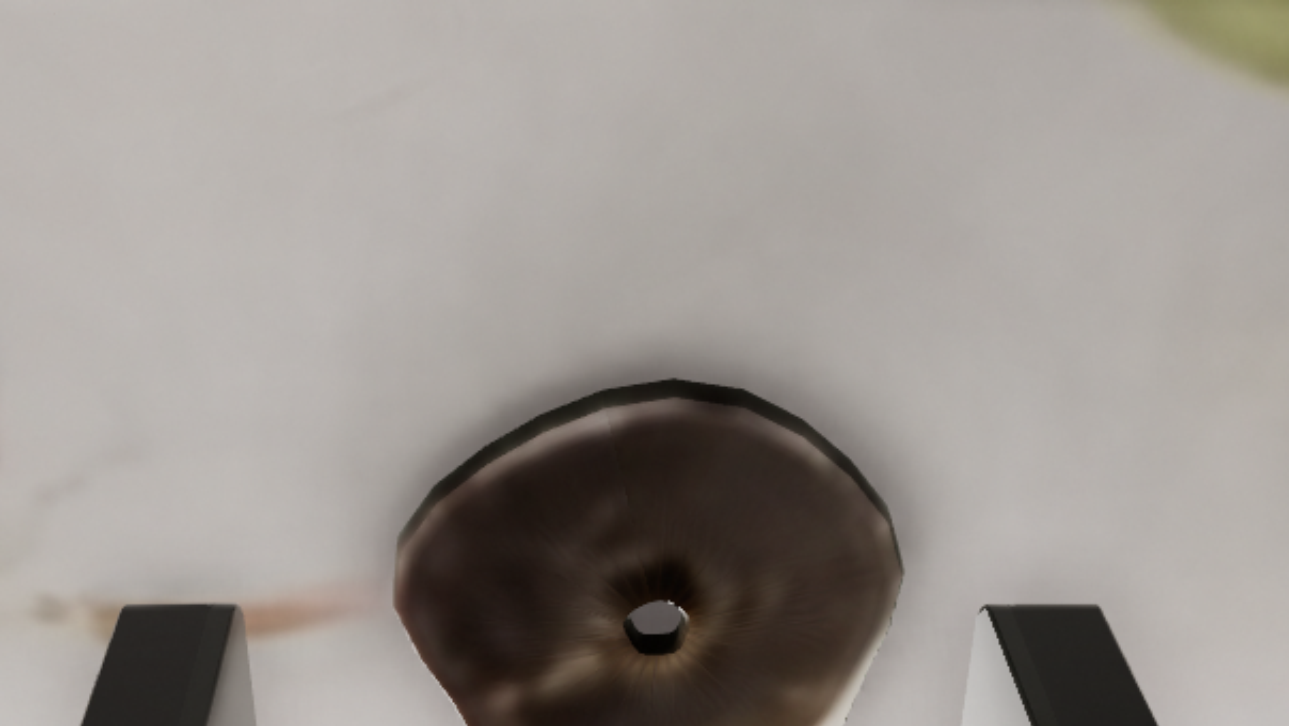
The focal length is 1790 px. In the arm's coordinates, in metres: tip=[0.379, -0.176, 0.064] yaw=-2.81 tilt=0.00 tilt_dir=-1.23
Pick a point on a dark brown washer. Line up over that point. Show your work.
Dark brown washer: at (530, 607)
Spot straight below the gripper: (602, 630)
Error right in the picture ≈ -0.005 m
Error up in the picture ≈ 0.003 m
Picture right, in the arm's axes = (cos(yaw), sin(yaw)) = (cos(-2.81), sin(-2.81)) = (-0.946, -0.326)
Picture up, in the arm's axes = (-sin(yaw), cos(yaw)) = (0.326, -0.946)
Move = error right × picture right + error up × picture up = -0.005 × (-0.946, -0.326) + 0.003 × (0.326, -0.946) = (0.006, -0.001) m
Target = tip + move = (0.379, -0.176) + (0.006, -0.001) = (0.385, -0.177) m
Distance to move = √(0.006² + (-0.001)²) = 0.006 m
Lined up before moving (within 0.02 m)? 0.006 < 0.02, so yes
